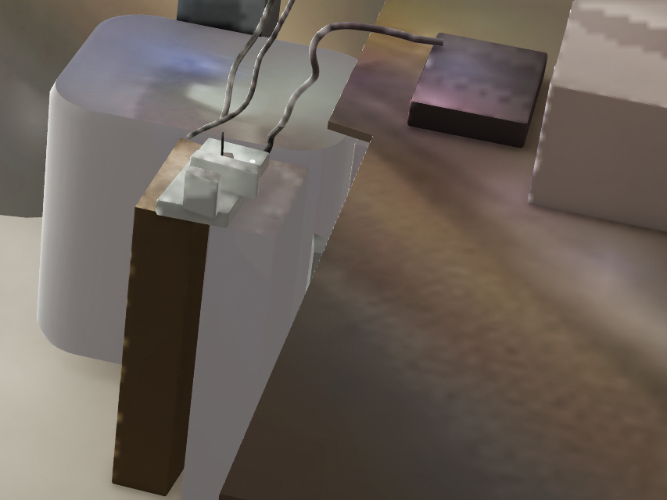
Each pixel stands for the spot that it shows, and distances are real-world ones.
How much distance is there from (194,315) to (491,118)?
58.7 cm

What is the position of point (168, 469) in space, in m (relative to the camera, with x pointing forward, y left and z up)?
(3.110, 0.239, -0.319)

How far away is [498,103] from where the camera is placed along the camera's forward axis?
2705mm

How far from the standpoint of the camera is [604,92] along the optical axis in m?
2.480

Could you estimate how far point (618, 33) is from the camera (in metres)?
2.630

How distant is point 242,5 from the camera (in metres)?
3.397

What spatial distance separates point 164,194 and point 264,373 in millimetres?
316

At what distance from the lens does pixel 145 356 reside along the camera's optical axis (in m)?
3.023

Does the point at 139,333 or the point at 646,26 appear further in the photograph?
the point at 139,333

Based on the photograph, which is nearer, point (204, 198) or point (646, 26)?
point (646, 26)

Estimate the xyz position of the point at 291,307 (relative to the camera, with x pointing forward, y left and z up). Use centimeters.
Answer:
(317.6, 6.2, -8.5)

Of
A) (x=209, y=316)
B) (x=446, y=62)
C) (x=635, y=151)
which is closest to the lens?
(x=635, y=151)

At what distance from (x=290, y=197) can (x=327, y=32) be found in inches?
10.93

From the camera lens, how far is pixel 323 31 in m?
2.813

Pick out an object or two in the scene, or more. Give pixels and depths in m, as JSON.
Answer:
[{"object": "dark case", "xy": [490, 89], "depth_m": 2.738}, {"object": "thin grey cord", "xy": [406, 36], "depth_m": 2.811}, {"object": "white blocky fixture", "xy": [213, 179], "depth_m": 2.827}]

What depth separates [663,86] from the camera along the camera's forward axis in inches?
98.99

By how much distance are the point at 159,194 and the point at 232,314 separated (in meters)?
0.194

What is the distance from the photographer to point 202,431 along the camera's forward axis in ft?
10.058
